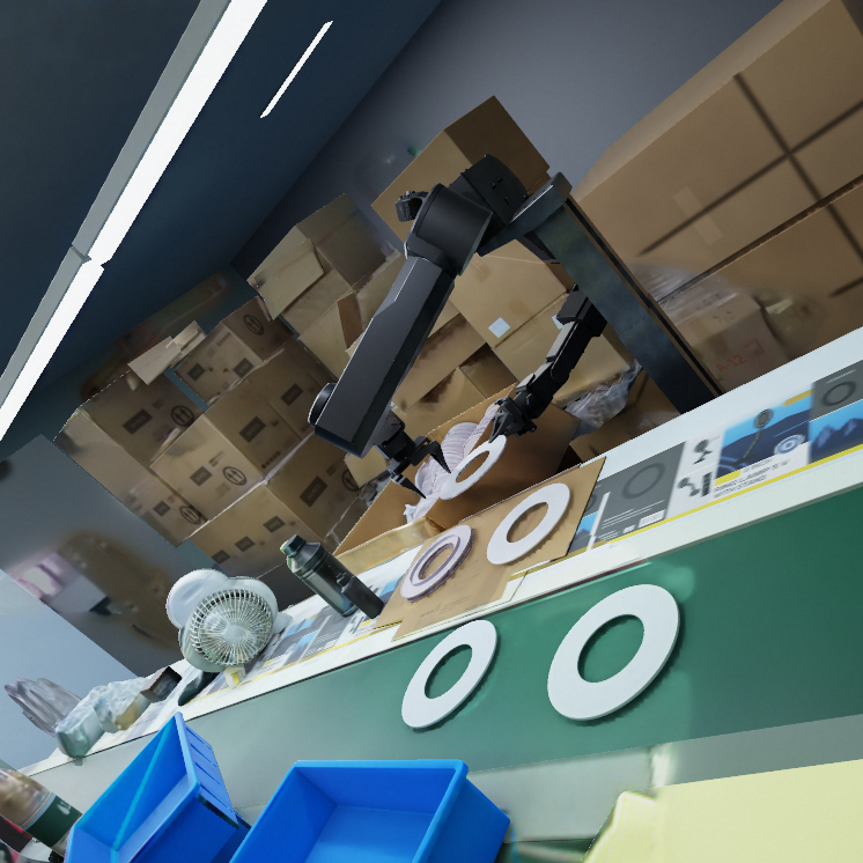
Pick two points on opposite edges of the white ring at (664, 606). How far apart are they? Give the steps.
True size ~ 19.6 cm
Edges: (556, 710), (671, 594)
Size in pixels = sqrt((671 - 556)**2 + (710 - 594)**2) = 163 px
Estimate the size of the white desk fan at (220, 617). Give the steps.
True size ~ 27.7 cm
Edges: (178, 581), (260, 651)
Size in pixels = sqrt((260 - 178)**2 + (651 - 581)**2) = 108 px
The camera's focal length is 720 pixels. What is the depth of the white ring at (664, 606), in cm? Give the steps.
Depth = focal length * true size / size in pixels = 720 * 19.6 / 163 = 86.6 cm
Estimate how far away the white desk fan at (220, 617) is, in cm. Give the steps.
Depth = focal length * true size / size in pixels = 720 * 27.7 / 108 = 184.7 cm
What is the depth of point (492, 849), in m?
0.744
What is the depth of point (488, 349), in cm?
282.5
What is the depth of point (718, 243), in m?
2.102
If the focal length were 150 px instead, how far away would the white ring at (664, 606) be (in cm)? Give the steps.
Depth = focal length * true size / size in pixels = 150 * 19.6 / 163 = 18.0 cm
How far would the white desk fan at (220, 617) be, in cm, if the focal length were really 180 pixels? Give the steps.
Depth = focal length * true size / size in pixels = 180 * 27.7 / 108 = 46.2 cm
